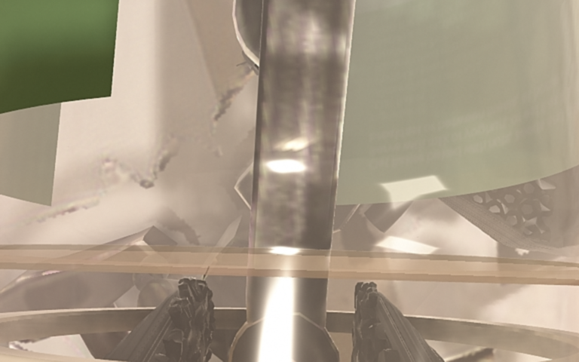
Input: What's the distance to the spot at pixel (32, 14) from the camera position? Reply in plain English.
Output: The spot at pixel (32, 14) sits about 0.045 m away.
Input: Measure the straight-line distance from the spot at pixel (80, 69) to the spot at pixel (30, 72). Reply in plain English.
Output: Best guess: 0.005 m.
Input: Is the spot at pixel (22, 36) more than 0.1 m from where the picture was taken?
Output: no
Input: does the spot at pixel (7, 96) exceed 0.08 m in distance from the camera
Output: no
Input: Distance of the spot at pixel (48, 31) from the lens? Reply in plain English.
Output: 0.044 m.
Input: Judging from the image, how far is the spot at pixel (78, 72) from the spot at pixel (32, 14)? Reply in plain English.
Output: Close to 0.008 m.
Input: Let me know the depth of the spot at pixel (80, 69). Reply in plain English.
Output: 0.042 m, roughly.
Input: Estimate the real-world distance between the spot at pixel (22, 36) and the spot at pixel (7, 96). Reply in plain English.
Output: Straight line: 0.005 m.
